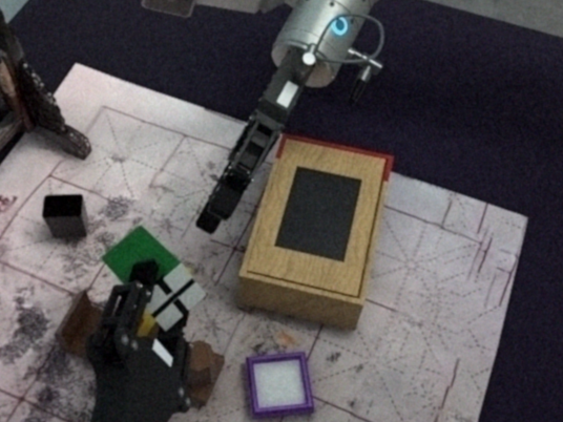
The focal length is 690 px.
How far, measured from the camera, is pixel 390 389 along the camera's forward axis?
1.891ft

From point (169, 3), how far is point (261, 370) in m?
0.31

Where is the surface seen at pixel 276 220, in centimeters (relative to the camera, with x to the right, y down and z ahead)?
(-0.4, 0.9, 59.9)

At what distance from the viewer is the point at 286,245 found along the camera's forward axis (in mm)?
586

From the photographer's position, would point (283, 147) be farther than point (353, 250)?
Yes

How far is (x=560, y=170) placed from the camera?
2.347 ft

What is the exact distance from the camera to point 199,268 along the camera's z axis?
630 mm

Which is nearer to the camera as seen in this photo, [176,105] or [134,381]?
[134,381]

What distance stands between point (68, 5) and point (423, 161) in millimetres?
453

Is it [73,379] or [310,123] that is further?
[310,123]

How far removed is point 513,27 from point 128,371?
64.5 centimetres

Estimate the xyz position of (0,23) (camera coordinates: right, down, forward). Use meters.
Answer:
(-0.235, -0.157, 0.573)

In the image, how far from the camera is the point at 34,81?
0.62 m

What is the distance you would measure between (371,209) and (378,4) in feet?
1.12

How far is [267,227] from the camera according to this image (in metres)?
0.59

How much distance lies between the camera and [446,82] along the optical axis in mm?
776

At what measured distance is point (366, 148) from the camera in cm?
71.9

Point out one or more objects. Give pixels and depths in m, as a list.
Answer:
- wooden box lid (330, 184): 0.623 m
- green block (125, 254): 0.485 m
- case (289, 299): 0.582 m
